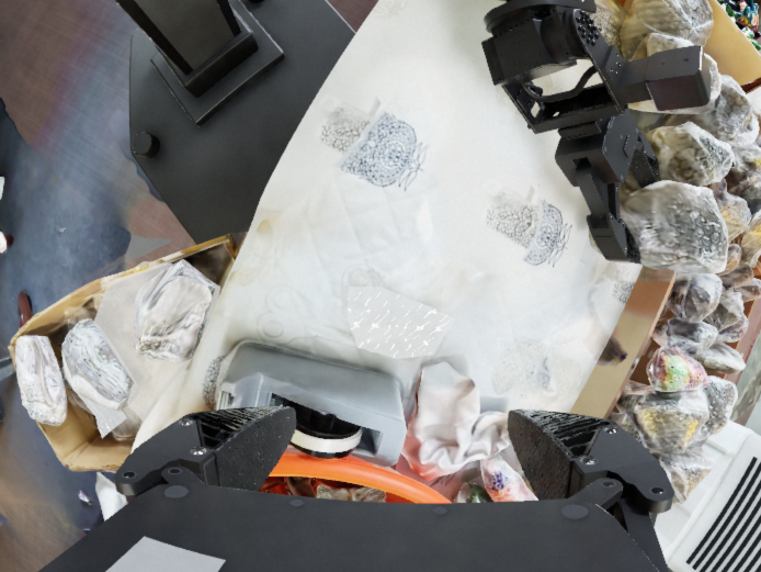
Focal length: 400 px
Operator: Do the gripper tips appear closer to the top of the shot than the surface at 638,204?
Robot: No.
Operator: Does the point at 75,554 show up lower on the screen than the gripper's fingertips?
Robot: Yes.
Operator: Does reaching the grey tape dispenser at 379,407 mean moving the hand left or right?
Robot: Left.
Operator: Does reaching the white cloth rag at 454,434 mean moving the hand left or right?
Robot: Right.
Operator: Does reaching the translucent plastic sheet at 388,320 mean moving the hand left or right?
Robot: Left.
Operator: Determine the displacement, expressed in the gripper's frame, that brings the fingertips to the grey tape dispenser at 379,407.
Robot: Left by 3.1 cm, down by 6.7 cm and forward by 19.2 cm.
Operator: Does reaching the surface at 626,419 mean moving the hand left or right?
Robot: Right.
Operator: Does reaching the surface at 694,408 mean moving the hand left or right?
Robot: Right.
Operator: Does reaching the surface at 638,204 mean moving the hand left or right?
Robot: Right.
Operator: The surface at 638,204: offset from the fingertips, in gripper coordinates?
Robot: Right by 26.0 cm, up by 14.0 cm and forward by 22.8 cm.
